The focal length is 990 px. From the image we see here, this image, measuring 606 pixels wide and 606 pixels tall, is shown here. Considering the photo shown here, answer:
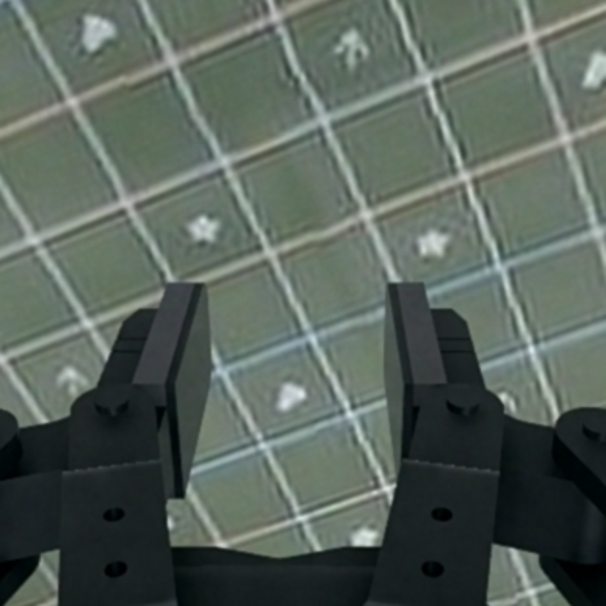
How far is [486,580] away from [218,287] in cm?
36.9

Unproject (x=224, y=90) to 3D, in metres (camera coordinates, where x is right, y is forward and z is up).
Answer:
(-0.033, 0.422, 0.091)

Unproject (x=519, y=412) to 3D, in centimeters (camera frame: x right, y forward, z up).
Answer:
(10.9, 49.8, -5.5)

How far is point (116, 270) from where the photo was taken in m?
0.464

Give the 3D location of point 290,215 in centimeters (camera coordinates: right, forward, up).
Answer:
(-0.6, 44.9, 4.0)

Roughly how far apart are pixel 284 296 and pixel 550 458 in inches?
13.13

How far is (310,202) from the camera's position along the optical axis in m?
0.446

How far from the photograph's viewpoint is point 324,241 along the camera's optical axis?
0.455 m

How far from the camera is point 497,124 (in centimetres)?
42.6

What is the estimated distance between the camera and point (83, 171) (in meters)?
0.441

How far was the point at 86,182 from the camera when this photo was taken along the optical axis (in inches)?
17.45

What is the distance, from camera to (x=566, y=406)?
49.5 centimetres

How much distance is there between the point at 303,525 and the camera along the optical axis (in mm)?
535

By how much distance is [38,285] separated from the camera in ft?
1.538
